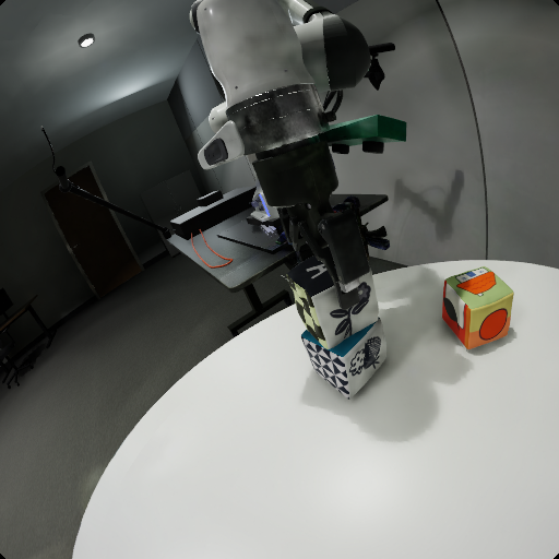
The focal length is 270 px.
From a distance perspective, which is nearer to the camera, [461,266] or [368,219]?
[461,266]

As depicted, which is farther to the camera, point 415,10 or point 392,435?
point 415,10

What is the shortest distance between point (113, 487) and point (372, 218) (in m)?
1.964

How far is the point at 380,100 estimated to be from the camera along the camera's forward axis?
1213mm

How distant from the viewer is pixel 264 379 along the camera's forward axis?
0.401 metres

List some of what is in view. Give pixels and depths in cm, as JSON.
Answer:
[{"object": "white patterned block", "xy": [365, 345], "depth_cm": 29.8}]

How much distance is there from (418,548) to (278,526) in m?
0.145

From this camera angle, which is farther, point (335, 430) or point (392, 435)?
point (335, 430)

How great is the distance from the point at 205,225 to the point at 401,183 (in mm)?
1161

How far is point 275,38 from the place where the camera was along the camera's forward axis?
0.155 m

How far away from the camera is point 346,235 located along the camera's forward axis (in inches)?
8.20

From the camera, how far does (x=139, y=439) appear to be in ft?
1.163

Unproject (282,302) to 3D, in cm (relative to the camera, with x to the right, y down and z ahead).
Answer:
(2.0, 17.2, 196.8)

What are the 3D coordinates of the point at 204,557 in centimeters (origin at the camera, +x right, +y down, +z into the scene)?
(-8.3, 30.7, 17.5)

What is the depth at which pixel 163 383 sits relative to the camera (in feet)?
5.262

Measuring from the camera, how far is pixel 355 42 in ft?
0.663

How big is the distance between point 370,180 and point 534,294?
151.0 centimetres

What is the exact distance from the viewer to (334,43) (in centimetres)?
20.4
